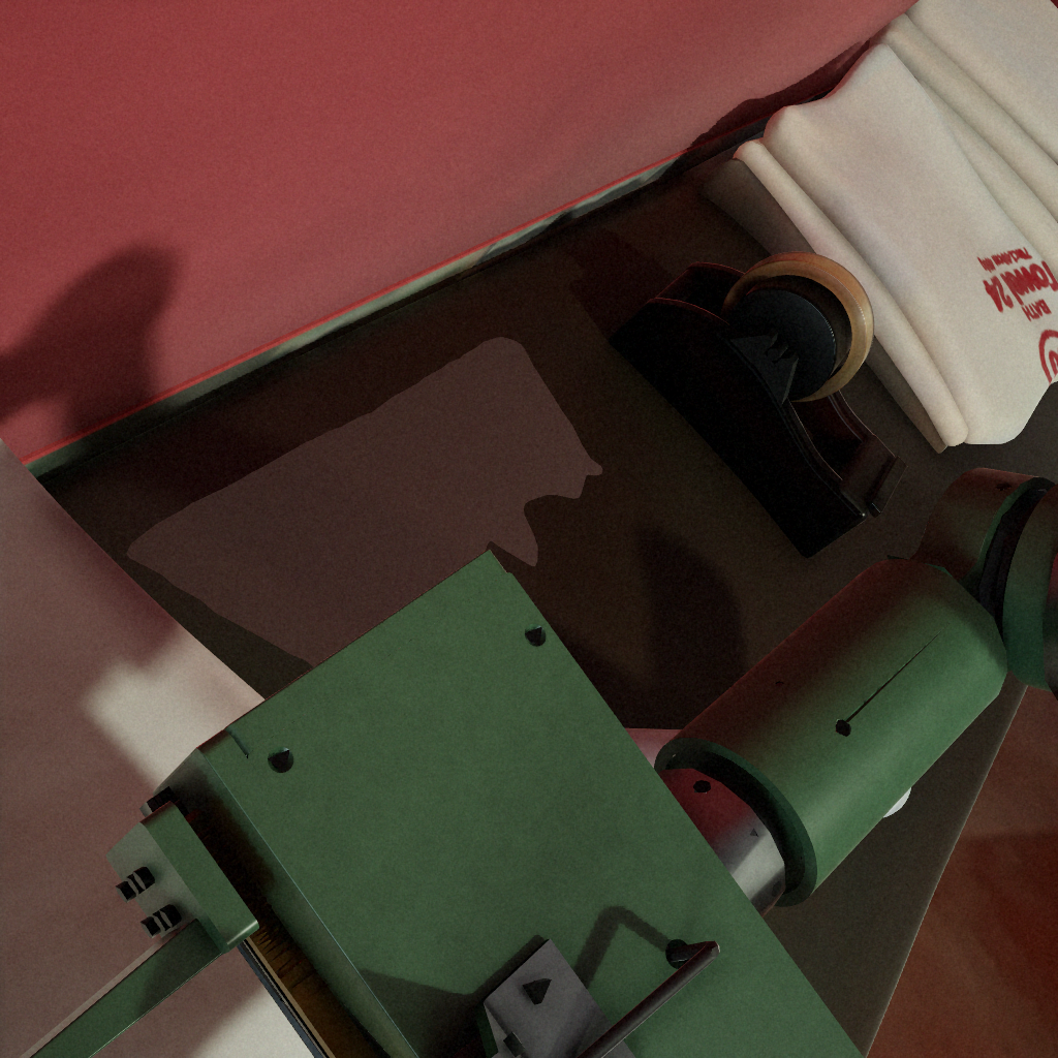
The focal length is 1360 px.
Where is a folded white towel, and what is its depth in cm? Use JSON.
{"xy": [782, 232], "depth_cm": 105.9}
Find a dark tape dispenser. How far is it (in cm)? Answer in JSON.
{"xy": [803, 469], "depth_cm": 84.3}
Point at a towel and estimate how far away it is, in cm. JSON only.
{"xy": [940, 398], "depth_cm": 105.4}
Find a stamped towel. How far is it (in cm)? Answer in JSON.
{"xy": [876, 196], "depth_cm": 107.3}
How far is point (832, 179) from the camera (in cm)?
105.6
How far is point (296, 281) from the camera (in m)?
0.631
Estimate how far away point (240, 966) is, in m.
0.354
